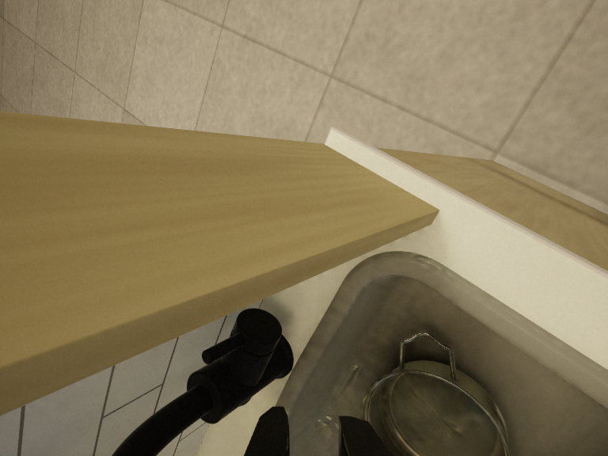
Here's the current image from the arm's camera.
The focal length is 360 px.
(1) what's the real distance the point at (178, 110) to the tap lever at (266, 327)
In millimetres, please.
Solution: approximately 1297 mm
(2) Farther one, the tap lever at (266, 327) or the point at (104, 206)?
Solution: the tap lever at (266, 327)
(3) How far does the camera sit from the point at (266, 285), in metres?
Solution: approximately 0.079 m
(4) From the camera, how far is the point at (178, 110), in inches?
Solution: approximately 52.5 in
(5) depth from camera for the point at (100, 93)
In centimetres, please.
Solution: approximately 162.5 cm
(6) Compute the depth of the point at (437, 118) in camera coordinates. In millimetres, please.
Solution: approximately 821 mm
